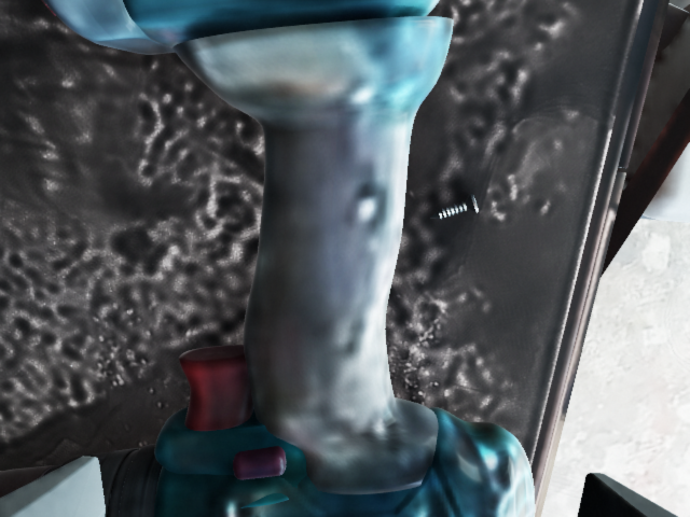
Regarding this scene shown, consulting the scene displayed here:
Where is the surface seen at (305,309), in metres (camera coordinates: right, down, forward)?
(-0.011, 0.014, 0.160)

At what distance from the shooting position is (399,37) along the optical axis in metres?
0.134

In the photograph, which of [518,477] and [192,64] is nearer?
[192,64]

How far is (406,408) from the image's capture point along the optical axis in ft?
0.607

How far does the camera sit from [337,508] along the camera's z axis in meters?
0.171

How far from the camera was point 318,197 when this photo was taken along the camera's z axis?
0.503 feet

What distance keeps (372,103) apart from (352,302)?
0.053 meters

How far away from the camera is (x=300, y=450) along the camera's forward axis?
0.575 ft

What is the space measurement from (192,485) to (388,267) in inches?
3.40

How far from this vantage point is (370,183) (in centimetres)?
15.4

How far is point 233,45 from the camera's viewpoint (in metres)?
0.133

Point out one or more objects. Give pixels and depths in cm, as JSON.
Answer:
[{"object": "screw", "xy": [466, 205], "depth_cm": 19.4}]

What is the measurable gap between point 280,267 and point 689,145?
0.652 meters

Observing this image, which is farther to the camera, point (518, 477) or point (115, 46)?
point (518, 477)

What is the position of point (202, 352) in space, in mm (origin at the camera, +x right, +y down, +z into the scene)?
(-44, 29, 181)

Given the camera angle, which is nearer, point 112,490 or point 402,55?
point 402,55

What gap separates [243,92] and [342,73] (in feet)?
0.082

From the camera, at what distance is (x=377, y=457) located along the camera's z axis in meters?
0.171
